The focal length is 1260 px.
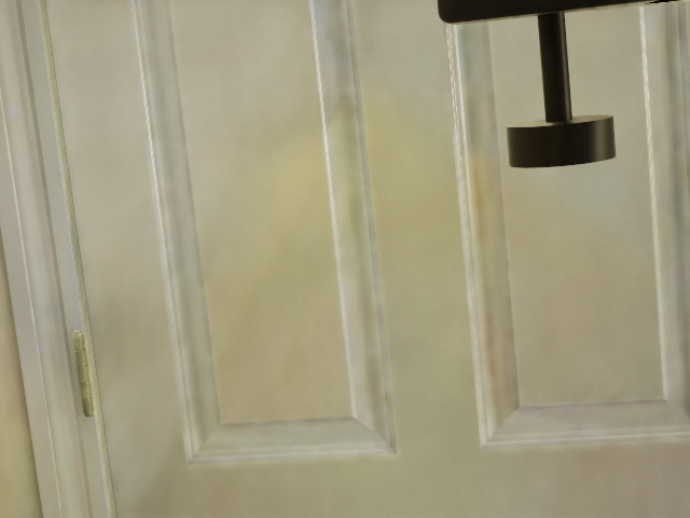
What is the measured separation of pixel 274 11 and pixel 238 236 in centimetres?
25.7

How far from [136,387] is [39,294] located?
15.8 cm

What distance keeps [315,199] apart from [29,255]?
0.34m

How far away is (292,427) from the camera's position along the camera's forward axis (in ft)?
4.84

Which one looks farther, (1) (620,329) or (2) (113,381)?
(2) (113,381)

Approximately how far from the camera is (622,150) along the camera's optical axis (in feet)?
4.47

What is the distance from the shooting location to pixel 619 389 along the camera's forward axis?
1.41 metres

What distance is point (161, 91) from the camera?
1.43 m

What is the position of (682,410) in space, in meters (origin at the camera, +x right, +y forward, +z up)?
(0.378, 1.412, -0.170)

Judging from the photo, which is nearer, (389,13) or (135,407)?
(389,13)

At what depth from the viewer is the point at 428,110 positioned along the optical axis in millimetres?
1383

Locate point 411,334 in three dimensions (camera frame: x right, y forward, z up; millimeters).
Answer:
(75, 1430, -85)

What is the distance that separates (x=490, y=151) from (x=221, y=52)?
0.32 metres

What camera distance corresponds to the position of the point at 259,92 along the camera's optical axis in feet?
4.61

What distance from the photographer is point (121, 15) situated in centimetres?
141.2

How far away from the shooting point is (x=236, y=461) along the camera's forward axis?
1.49m

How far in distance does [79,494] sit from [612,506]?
2.066 ft

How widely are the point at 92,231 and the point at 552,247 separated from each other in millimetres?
528

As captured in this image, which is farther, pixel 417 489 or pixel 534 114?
pixel 417 489

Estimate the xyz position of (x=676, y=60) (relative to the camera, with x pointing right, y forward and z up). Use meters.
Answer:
(0.353, 1.344, 0.211)

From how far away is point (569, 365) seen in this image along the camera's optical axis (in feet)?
4.63
